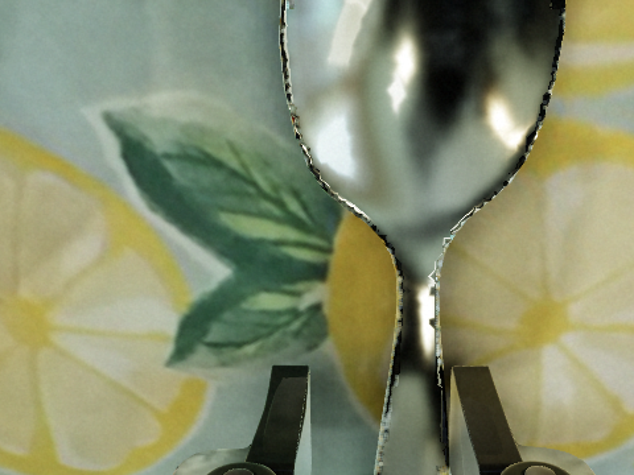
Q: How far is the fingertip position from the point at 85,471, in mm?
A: around 68 mm
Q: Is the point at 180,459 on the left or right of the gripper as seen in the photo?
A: left
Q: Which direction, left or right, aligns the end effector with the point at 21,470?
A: left
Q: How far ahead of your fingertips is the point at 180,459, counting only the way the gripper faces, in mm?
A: around 12 mm
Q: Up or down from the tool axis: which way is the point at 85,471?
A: down
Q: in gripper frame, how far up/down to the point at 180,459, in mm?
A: 18 mm down
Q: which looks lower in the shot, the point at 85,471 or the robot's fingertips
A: the point at 85,471
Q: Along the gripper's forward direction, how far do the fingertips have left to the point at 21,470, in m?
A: around 0.014 m
